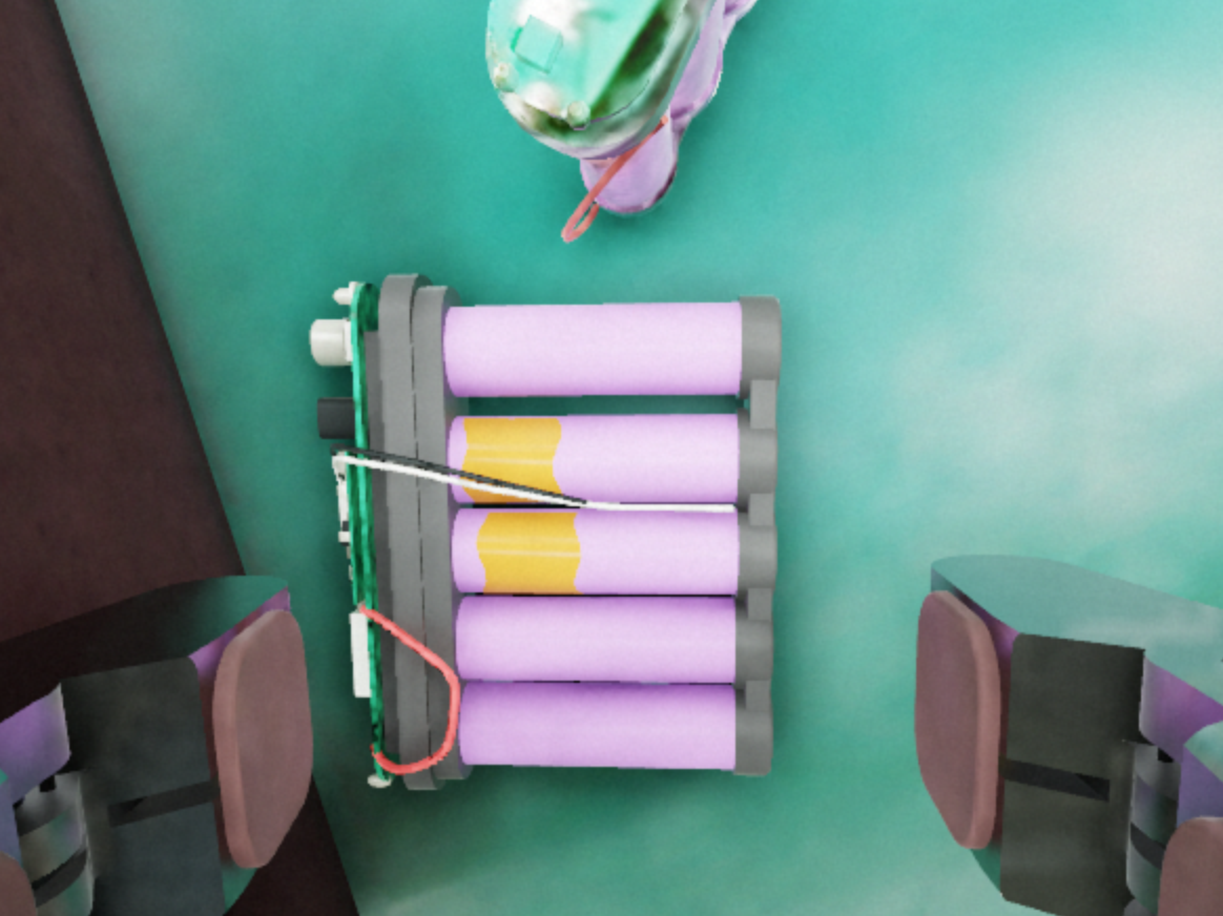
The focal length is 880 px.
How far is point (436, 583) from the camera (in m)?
0.189
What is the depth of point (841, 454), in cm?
20.1
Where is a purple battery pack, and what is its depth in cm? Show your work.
Location: (406, 425)
Endpoints: (546, 305), (546, 764)
Size in pixels = 764 - 305 = 459 px
Physical size ≈ 9.9 cm
Depth = focal length × physical size / size in pixels = 880 × 9.9 / 459 = 19.0 cm
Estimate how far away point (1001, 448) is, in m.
0.198
